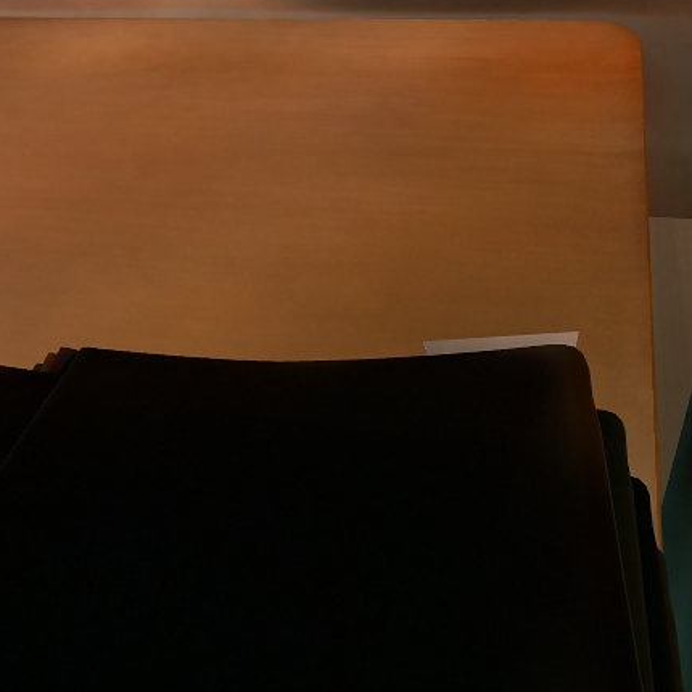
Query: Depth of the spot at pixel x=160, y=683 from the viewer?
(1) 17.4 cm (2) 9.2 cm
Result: 1
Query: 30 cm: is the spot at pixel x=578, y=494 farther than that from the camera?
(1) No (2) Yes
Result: 1
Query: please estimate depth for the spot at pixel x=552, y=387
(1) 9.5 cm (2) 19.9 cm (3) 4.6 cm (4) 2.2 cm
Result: 2
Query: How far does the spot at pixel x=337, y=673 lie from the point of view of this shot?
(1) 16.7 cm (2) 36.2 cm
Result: 1
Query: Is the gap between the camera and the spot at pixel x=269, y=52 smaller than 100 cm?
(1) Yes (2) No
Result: 1
